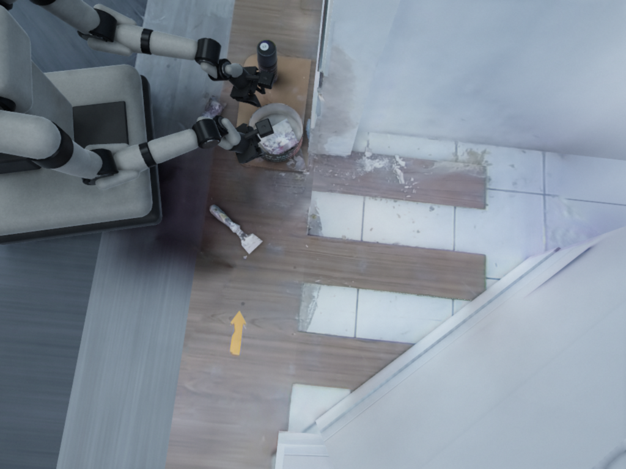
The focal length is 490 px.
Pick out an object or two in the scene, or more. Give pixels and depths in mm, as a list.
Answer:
- putty bucket [276, 112]: 1626 mm
- stained putty knife [250, 241]: 1549 mm

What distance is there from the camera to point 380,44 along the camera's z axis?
3.333ft

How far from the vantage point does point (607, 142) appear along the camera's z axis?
1.565 m

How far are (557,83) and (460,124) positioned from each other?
324 millimetres

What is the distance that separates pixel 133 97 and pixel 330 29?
73.1 cm

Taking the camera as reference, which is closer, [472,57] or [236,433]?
[472,57]

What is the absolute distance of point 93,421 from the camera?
141.6 cm

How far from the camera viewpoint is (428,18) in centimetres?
107.2

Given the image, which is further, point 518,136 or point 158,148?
point 518,136

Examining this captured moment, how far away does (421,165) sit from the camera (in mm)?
1638

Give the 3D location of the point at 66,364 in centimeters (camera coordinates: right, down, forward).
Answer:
(-72.3, 38.4, 144.5)

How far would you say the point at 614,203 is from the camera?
1648 millimetres

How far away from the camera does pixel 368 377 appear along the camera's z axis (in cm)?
148.2

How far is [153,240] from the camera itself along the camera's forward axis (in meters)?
1.537

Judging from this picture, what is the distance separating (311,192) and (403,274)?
1.297 ft

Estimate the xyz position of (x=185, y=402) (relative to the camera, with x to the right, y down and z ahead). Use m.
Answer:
(-0.373, 0.491, 1.440)

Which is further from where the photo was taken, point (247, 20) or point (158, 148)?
point (247, 20)

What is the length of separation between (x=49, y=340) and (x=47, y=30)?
104.1 cm
